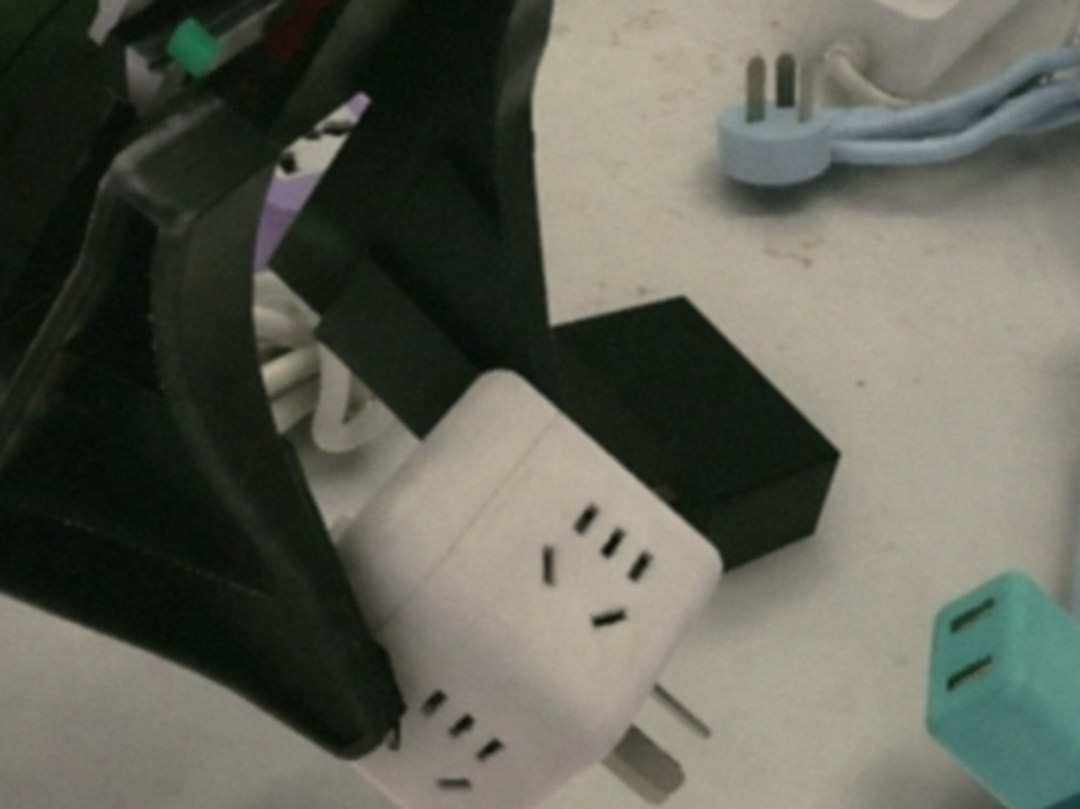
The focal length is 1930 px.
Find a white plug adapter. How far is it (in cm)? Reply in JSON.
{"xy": [490, 598], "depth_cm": 32.1}
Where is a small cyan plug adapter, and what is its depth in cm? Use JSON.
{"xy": [1022, 721], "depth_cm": 40.0}
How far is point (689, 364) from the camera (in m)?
0.505
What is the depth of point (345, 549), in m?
0.319
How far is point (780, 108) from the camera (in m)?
0.620
